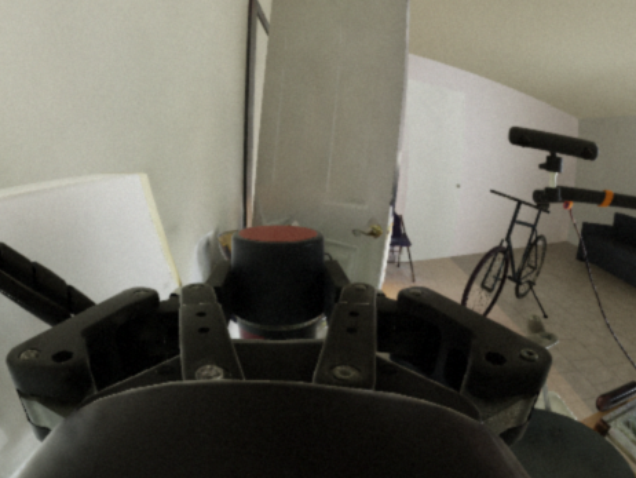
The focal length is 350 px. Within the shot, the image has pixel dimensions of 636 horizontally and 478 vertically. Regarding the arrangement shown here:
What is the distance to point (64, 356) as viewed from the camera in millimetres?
65

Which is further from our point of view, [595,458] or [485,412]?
[595,458]

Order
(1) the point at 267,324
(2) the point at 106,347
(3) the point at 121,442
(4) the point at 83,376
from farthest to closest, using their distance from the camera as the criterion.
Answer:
(1) the point at 267,324 → (2) the point at 106,347 → (4) the point at 83,376 → (3) the point at 121,442

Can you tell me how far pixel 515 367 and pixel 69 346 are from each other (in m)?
0.11

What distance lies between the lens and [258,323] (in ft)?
0.45

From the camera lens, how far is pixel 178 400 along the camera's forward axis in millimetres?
26

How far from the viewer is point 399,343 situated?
0.372 feet

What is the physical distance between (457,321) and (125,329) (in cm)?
10.7

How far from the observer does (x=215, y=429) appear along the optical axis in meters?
0.02

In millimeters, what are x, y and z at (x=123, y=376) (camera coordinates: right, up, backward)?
(-59, -43, -91)

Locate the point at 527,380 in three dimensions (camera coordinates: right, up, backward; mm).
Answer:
(50, -33, -68)

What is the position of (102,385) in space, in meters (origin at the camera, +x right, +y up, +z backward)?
(-0.062, -0.043, -0.082)

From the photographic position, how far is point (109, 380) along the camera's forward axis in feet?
0.28

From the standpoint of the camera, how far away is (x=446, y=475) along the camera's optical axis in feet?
0.07

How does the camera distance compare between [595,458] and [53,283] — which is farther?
[595,458]

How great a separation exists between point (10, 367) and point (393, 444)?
8.4 cm

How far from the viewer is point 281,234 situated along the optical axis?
0.481 feet

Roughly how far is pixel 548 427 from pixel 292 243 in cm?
33.4

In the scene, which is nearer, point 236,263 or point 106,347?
point 106,347

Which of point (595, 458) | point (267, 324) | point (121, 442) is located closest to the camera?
point (121, 442)

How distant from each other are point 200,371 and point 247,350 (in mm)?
23

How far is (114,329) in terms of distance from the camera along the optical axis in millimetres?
88

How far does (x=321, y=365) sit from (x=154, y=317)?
0.214 ft
